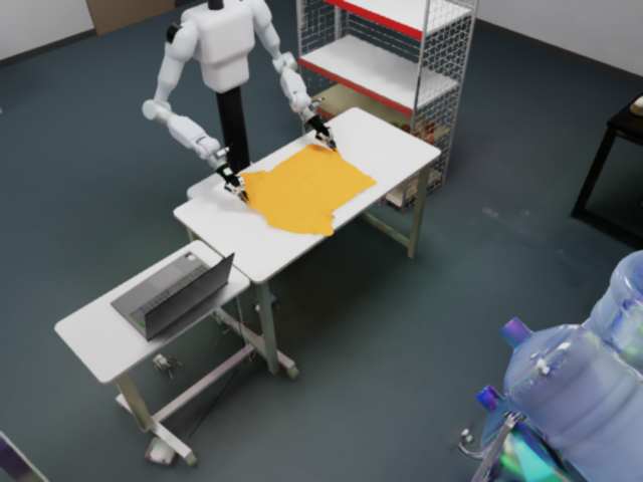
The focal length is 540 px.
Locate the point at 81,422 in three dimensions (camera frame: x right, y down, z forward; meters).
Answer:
(-1.117, 0.845, 2.529)

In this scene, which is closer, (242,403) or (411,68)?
(242,403)

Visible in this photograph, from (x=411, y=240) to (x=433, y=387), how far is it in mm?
870

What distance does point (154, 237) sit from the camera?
11.092 ft

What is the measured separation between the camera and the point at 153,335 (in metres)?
1.930

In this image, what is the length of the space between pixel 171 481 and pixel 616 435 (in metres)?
1.830

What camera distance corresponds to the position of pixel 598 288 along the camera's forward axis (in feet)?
9.970

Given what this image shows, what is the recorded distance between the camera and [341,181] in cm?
252.0

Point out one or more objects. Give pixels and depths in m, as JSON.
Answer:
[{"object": "grey laptop", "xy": [193, 283], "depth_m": 1.819}]

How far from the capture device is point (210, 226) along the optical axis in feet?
7.684

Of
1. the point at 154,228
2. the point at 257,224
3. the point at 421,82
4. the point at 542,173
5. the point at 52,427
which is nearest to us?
the point at 257,224

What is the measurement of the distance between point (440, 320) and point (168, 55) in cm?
187.9

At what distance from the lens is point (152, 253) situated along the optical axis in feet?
10.774

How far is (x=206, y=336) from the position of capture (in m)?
2.853

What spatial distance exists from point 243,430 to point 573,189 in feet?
8.672

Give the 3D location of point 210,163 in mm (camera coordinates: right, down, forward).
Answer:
(-485, -340, 2369)

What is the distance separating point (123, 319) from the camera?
6.562 feet

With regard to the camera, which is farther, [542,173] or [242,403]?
[542,173]
